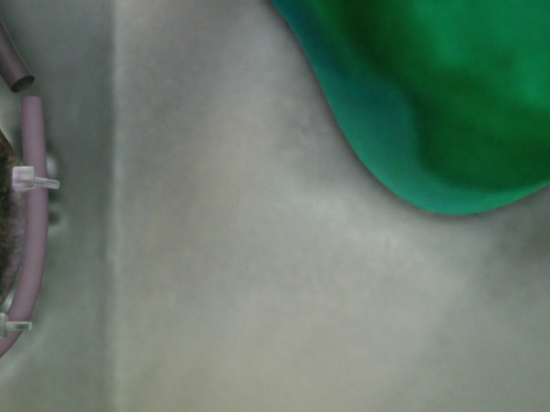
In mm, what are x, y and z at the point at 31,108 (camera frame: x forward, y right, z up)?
(290, -69, 28)

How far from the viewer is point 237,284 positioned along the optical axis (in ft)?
0.94

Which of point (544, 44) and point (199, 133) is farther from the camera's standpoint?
point (199, 133)

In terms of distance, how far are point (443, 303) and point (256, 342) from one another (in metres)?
0.05

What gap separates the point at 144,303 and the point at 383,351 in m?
0.07

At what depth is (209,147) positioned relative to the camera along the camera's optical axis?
299mm

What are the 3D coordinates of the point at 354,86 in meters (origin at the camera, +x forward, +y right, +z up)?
(0.285, 0.022, 0.033)

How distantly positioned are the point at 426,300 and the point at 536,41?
77mm

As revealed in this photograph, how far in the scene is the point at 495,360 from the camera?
0.28 m

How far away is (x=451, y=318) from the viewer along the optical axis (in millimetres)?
288

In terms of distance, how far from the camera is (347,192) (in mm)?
297

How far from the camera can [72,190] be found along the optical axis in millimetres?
294

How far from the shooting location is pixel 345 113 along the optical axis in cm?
29.1

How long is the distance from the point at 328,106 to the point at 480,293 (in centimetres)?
7.0

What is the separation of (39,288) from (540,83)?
0.477ft

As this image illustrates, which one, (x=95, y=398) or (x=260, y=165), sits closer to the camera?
(x=95, y=398)

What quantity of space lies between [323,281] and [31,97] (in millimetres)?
98

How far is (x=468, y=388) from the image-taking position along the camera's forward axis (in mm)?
282

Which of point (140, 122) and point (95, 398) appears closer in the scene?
point (95, 398)

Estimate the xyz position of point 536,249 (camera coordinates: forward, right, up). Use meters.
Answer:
(0.294, 0.074, -0.012)

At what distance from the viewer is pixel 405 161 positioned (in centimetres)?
28.1
